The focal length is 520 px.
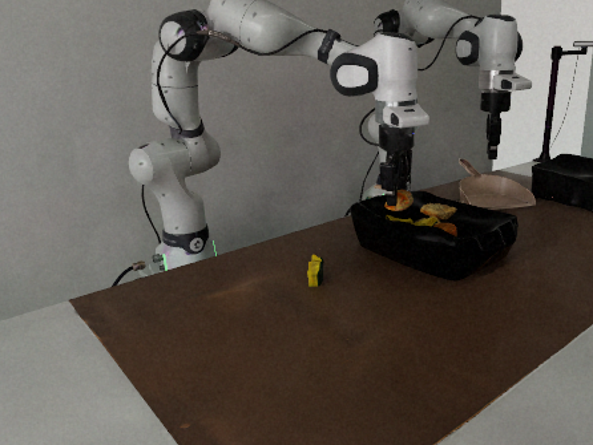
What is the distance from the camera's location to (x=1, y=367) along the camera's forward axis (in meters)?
0.945

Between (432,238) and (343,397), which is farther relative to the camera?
(432,238)

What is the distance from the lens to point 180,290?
46.39 inches

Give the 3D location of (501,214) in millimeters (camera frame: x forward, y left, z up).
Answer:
(1235, -502, 19)

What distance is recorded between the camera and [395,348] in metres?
0.904

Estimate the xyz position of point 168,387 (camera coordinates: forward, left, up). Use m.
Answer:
(0.852, 0.199, -0.258)

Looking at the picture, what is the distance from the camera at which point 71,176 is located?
170.0cm

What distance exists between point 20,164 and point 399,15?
4.008 ft

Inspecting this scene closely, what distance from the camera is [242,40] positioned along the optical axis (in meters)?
1.132

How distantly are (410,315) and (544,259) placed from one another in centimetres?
43.5

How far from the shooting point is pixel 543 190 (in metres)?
1.625

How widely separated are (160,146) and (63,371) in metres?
0.589

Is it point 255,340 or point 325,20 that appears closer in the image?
point 255,340

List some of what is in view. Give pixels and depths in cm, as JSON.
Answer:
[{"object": "beige dustpan", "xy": [471, 186], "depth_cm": 167.5}]

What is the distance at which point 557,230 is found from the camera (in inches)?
53.73

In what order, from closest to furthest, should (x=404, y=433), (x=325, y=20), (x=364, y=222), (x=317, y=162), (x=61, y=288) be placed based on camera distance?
1. (x=404, y=433)
2. (x=364, y=222)
3. (x=61, y=288)
4. (x=325, y=20)
5. (x=317, y=162)

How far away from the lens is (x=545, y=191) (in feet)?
5.302

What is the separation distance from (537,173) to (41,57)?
61.22 inches
